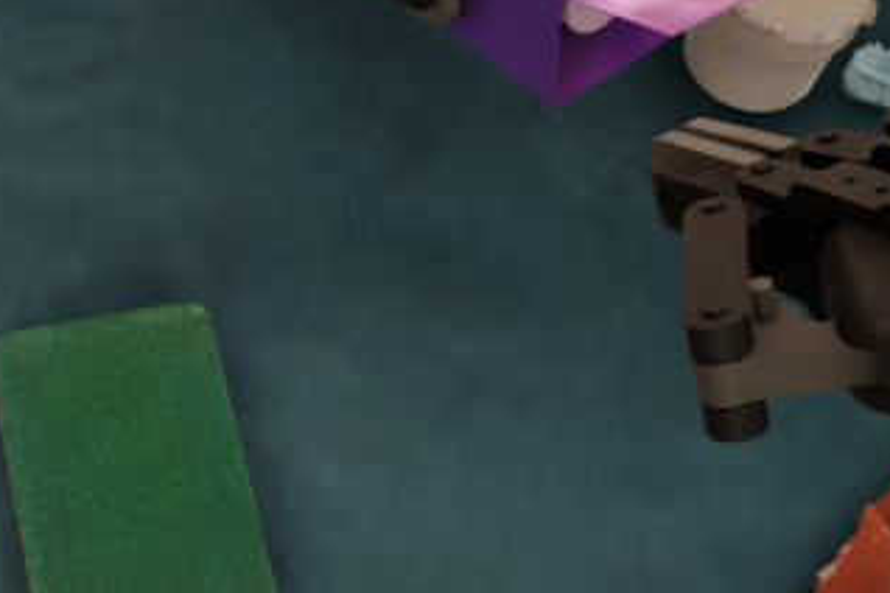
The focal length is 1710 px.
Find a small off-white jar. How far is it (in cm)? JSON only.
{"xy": [731, 68], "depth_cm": 59.3}
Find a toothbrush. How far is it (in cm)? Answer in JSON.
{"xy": [874, 68], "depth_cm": 60.5}
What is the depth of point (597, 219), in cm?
58.6
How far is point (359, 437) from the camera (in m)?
0.543
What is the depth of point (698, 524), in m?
0.536
